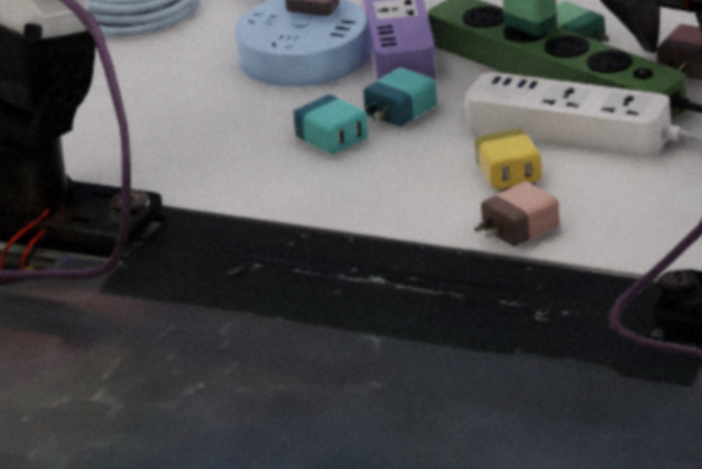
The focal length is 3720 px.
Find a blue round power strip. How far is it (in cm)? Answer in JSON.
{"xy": [271, 55], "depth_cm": 301.2}
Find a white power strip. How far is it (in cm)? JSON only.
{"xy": [595, 117], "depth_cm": 288.8}
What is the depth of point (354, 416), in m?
2.574
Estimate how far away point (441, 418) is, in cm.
256.8
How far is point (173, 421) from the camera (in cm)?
257.8
